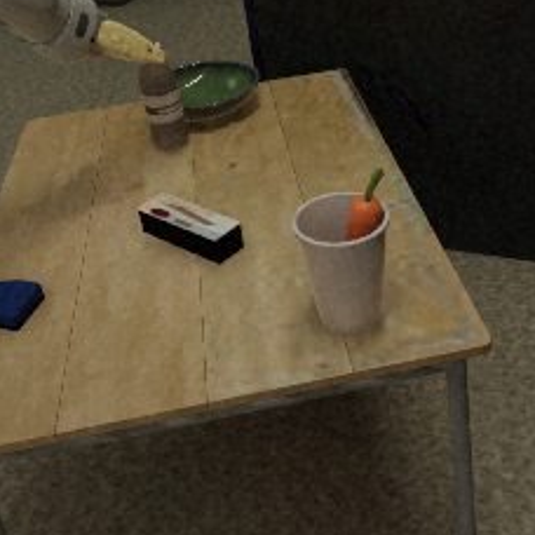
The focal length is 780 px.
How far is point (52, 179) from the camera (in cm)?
123.1
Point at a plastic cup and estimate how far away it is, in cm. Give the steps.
Pixel: (346, 289)
Endpoints: (340, 192), (340, 332)
Apparent size = 332 − 192 = 140 px
True size ≈ 15.2 cm
Depth = focal length × true size / apparent size = 780 × 15.2 / 140 = 84.7 cm
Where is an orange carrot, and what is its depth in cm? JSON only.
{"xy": [362, 219], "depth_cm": 80.7}
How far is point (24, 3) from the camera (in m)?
0.893
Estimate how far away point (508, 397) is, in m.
1.345
